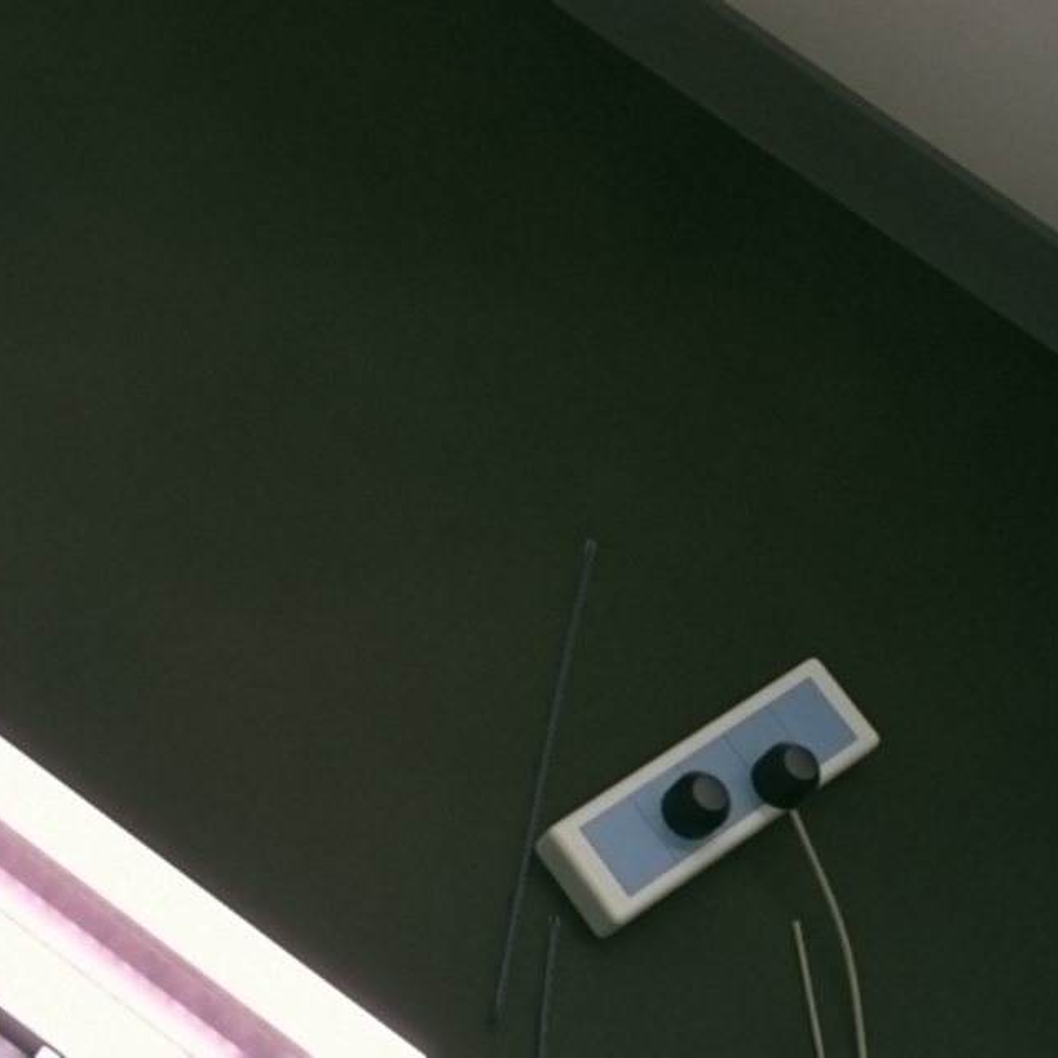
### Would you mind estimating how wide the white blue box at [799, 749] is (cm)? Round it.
The white blue box at [799, 749]: about 8 centimetres.

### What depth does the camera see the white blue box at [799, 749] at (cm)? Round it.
The white blue box at [799, 749] sits about 128 centimetres away.

